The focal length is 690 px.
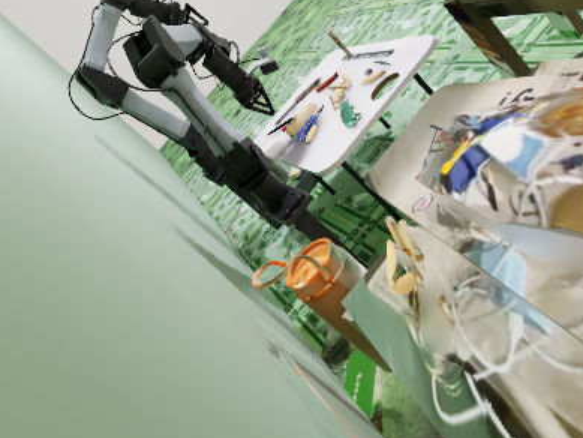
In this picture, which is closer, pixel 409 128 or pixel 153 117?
pixel 409 128

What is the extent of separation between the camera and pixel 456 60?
1.942 meters

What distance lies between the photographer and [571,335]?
735mm

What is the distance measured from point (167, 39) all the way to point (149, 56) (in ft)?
0.167

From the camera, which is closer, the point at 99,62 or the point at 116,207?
the point at 116,207

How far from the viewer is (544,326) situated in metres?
0.770

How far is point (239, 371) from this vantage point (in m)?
0.758

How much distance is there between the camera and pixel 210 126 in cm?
141.1

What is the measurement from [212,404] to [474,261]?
0.463 metres

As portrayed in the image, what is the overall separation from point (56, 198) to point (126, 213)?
31.0 cm

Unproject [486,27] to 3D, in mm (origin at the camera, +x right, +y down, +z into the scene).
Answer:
(411, -403, 1454)

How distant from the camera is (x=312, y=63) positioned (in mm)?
3019

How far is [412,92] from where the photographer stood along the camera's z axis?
6.621ft

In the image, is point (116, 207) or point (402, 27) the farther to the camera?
point (402, 27)

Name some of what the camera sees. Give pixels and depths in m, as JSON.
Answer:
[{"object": "wooden sticks", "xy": [409, 246], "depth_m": 1.004}, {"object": "wooden block", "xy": [306, 116], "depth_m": 1.701}, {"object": "green utility knife", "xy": [348, 107], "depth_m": 1.520}]

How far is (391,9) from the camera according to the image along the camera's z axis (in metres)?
2.694

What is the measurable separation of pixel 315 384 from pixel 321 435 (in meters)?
0.289

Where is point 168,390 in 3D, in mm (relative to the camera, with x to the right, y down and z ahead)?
(-93, 130, 520)
